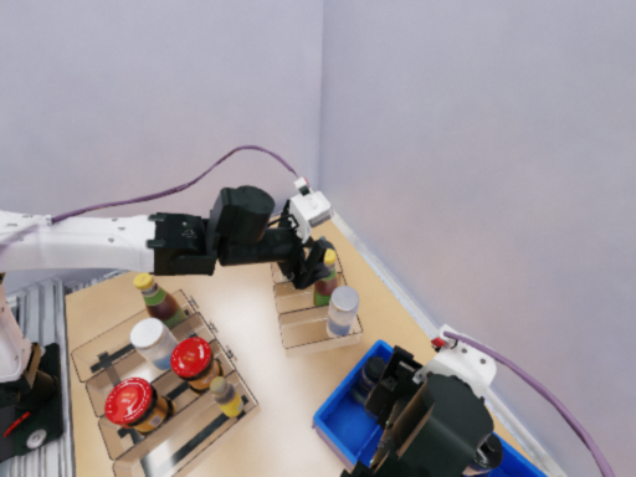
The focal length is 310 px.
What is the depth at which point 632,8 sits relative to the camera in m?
0.288

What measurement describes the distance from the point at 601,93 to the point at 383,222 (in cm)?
48.6

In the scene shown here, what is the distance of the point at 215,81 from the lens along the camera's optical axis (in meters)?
0.670

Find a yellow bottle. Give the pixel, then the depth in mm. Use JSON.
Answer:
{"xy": [235, 403], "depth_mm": 537}

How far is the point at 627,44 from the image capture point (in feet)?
0.980

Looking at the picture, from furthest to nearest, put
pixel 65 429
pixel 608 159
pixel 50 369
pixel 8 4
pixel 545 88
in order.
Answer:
pixel 50 369 > pixel 65 429 > pixel 8 4 > pixel 545 88 > pixel 608 159

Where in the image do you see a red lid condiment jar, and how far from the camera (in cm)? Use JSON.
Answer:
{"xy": [164, 409], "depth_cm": 54.4}

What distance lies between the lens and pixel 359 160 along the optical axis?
2.532 feet

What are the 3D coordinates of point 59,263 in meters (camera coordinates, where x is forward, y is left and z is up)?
(0.362, 0.306, -0.030)

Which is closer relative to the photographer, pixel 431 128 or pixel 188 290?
pixel 431 128

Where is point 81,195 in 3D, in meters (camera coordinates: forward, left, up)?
(0.679, 0.524, 0.095)

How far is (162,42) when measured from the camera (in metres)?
0.581

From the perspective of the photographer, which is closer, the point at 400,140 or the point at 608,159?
the point at 608,159

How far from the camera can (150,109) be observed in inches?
25.29

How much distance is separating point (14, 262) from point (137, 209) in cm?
45.1

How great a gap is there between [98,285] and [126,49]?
0.549 metres

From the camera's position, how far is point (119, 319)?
0.714m

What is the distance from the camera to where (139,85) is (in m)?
0.605

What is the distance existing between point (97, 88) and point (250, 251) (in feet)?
1.487
